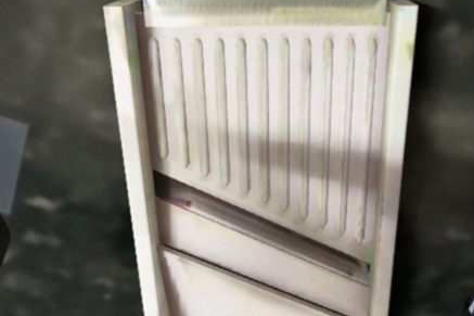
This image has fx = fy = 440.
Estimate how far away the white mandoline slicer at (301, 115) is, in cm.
12.8
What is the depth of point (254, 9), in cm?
12.3
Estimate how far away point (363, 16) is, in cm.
12.3
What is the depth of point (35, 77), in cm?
14.1
